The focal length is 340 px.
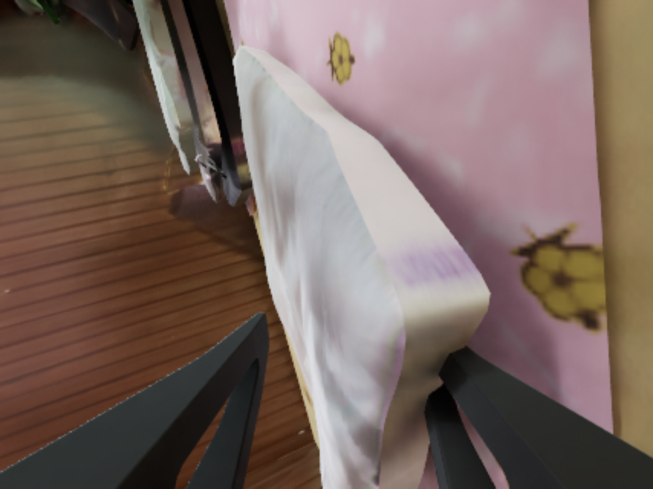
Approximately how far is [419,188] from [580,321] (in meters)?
0.06

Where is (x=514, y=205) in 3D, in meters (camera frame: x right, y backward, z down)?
(0.048, -0.084, -0.010)

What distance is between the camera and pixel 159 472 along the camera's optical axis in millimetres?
53

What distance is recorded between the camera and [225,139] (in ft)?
1.27

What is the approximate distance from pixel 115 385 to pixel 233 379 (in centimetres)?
56.9

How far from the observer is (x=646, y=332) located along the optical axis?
6.8cm

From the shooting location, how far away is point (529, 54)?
2.83 inches

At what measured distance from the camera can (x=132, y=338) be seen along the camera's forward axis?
539 mm

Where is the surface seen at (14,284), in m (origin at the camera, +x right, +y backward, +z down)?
(-0.453, -0.502, 0.059)

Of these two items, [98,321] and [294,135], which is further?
[98,321]

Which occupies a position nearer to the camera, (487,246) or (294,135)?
(487,246)

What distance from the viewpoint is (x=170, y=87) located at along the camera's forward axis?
329 millimetres

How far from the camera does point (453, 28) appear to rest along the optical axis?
0.292 feet

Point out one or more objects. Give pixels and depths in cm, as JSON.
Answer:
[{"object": "folded cloth", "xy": [167, 84], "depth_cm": 32.8}]

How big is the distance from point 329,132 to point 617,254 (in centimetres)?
9.1

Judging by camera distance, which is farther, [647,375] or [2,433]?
[2,433]

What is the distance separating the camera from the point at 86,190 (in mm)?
537

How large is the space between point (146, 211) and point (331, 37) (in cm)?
50.6
